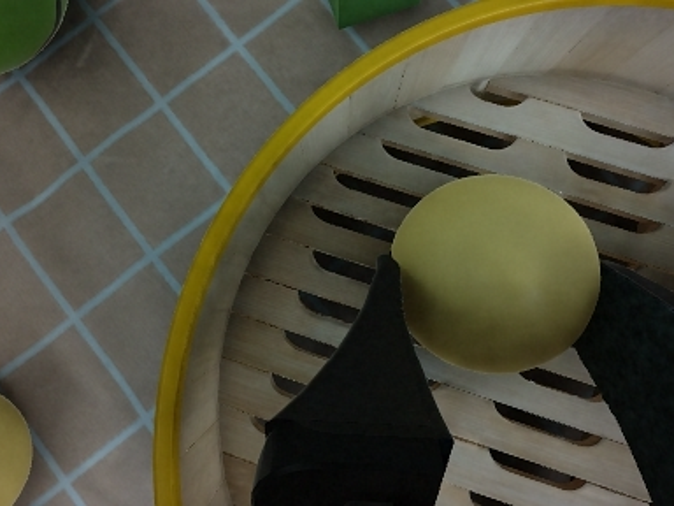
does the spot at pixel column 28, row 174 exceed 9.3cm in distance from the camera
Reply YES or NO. YES.
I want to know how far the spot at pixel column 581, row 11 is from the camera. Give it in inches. 4.2in.
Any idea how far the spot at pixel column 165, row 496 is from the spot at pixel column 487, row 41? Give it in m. 0.139m.
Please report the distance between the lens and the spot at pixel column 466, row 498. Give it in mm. 128mm.
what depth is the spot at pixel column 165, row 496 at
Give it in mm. 91mm.
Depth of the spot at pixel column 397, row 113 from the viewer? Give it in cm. 13.8cm.
